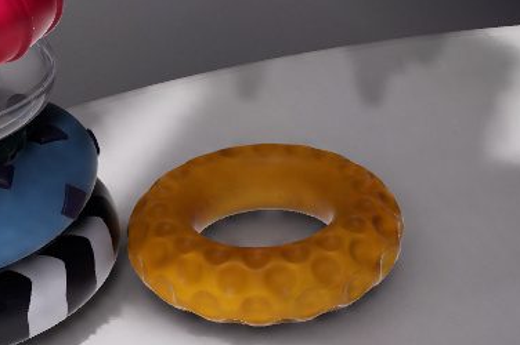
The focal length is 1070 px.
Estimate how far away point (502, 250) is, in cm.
34.1
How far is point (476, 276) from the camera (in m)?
0.330
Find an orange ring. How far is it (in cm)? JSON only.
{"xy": [166, 249], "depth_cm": 32.2}
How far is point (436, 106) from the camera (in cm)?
43.4
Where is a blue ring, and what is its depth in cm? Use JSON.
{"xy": [13, 227], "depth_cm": 29.9}
